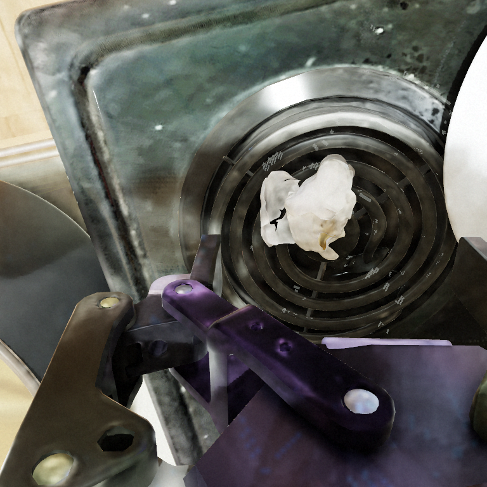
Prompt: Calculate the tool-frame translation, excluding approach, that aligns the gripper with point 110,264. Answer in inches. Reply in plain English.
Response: The alignment correction needed for point 110,264 in gripper coordinates is 4.7 inches to the left and 2.1 inches down.

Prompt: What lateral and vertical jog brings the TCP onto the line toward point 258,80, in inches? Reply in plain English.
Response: Centering the claw on point 258,80 means moving it 1.1 inches to the left and 2.1 inches up.

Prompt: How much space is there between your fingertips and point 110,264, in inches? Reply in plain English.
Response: Distance from the claw tips to point 110,264 is estimated at 6.0 inches.

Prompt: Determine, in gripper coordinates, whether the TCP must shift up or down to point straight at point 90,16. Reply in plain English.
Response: In the gripper's frame, pointing straight at point 90,16 requires the gripper to move up.

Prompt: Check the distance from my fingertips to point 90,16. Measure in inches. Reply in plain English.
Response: Measured at the fingertips, my distance to point 90,16 is 6.4 inches.

